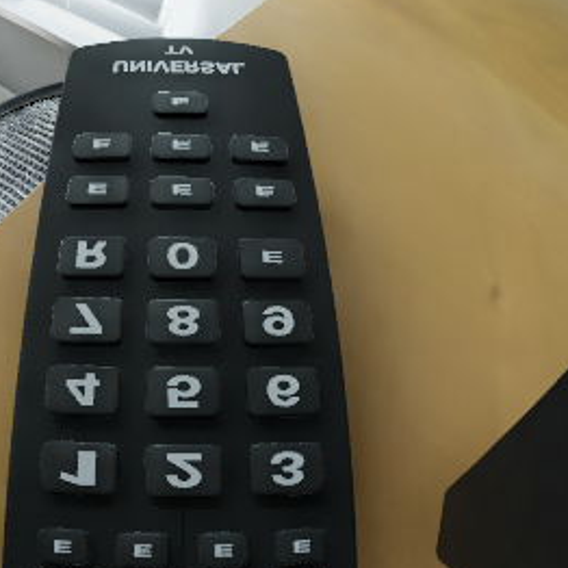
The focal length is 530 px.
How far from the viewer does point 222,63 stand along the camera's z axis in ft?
0.341

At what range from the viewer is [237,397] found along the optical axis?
0.245 ft

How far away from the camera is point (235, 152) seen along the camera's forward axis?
0.092m

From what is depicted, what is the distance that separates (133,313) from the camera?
0.251 feet

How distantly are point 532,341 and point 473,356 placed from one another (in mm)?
19

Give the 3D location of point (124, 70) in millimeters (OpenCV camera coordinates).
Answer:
(-31, -43, 98)

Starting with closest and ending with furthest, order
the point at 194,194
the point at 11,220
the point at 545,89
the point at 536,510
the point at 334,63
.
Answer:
the point at 536,510
the point at 194,194
the point at 11,220
the point at 334,63
the point at 545,89

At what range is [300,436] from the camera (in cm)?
7.4

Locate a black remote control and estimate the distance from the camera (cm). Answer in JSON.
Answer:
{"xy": [183, 339], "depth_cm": 7.5}

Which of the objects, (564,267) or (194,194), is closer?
(194,194)

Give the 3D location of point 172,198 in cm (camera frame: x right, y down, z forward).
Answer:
(-1.8, -1.4, 8.5)

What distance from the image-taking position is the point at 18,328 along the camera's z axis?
9.6 cm

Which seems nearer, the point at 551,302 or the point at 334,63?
the point at 551,302

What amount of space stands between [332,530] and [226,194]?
0.183 feet

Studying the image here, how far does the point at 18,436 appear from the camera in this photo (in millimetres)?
65

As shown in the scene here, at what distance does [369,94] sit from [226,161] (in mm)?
72

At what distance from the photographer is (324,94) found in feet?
0.468

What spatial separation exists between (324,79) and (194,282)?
3.58 inches
